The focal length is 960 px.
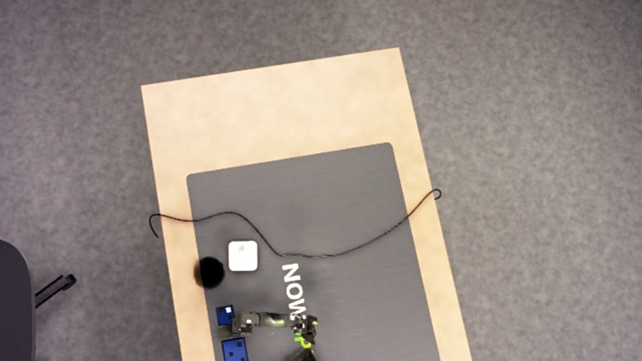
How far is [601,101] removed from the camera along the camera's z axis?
3504 millimetres

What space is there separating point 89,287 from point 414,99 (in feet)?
4.278

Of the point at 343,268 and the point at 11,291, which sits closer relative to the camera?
the point at 343,268

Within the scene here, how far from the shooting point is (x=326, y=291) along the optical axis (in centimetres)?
247.1

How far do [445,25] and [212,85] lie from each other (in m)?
1.243

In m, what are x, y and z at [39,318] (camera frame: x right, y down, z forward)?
(-0.917, 0.450, 3.136)

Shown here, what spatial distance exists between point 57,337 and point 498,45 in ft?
6.098

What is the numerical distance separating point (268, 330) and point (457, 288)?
1027mm

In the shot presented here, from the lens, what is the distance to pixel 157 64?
342.0 centimetres

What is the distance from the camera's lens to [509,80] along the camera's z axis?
11.489 feet

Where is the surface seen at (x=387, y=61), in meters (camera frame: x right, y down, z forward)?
(0.185, -0.330, 2.671)

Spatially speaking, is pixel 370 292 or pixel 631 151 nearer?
pixel 370 292

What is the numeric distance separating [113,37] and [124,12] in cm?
10.5

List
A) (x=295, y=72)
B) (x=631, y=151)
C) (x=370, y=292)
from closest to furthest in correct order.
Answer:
(x=370, y=292) → (x=295, y=72) → (x=631, y=151)

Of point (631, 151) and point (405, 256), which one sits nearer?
point (405, 256)

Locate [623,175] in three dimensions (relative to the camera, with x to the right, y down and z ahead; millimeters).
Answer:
(1078, -16, 3427)

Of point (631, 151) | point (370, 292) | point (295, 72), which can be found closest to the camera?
point (370, 292)

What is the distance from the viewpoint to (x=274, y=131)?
2587mm

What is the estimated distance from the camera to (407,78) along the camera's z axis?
136.80 inches

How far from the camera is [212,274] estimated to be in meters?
2.462

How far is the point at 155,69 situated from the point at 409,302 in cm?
142.8

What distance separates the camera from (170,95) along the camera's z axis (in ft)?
8.514

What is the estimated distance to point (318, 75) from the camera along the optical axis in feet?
8.673
